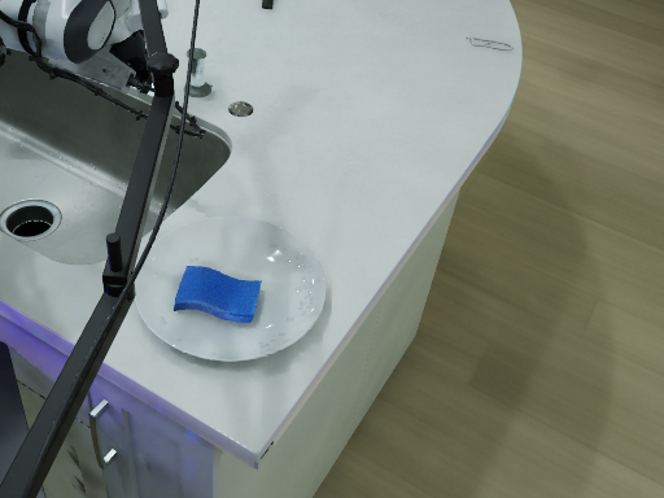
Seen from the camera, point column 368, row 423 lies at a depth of 2.06 m.
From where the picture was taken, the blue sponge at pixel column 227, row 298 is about 1.06 m away.
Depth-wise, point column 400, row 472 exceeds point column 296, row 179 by 0.68 m.
